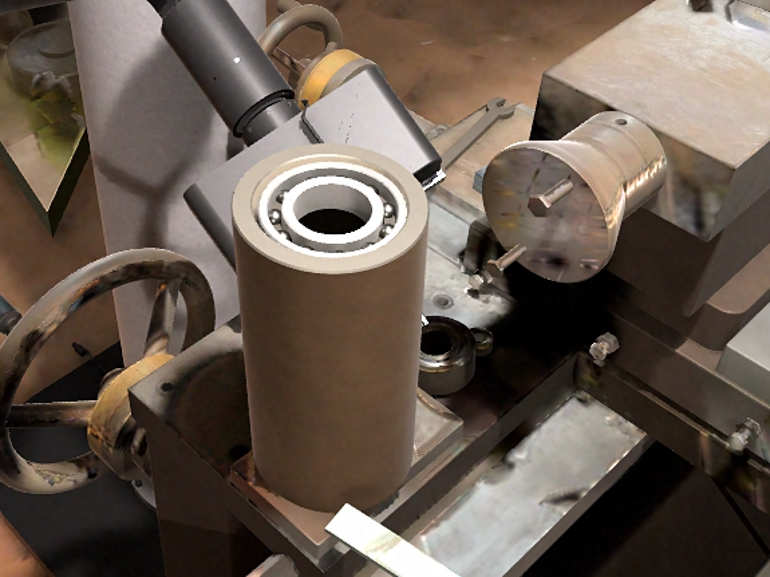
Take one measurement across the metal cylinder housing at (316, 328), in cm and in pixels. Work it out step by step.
Real size ≈ 8.8 cm
Edges: (242, 335), (421, 319)
Size in pixels = √((421 − 242)² + (335 − 319)²) = 180 px
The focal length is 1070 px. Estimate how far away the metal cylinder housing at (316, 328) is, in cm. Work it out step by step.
Depth = focal length × real size / size in pixels = 1070 × 8.8 / 180 = 52.3 cm
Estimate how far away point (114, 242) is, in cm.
110.4
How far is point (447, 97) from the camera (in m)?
2.117
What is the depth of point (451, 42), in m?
2.258
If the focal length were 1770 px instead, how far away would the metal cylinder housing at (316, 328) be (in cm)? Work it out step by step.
Depth = focal length × real size / size in pixels = 1770 × 8.8 / 180 = 86.5 cm
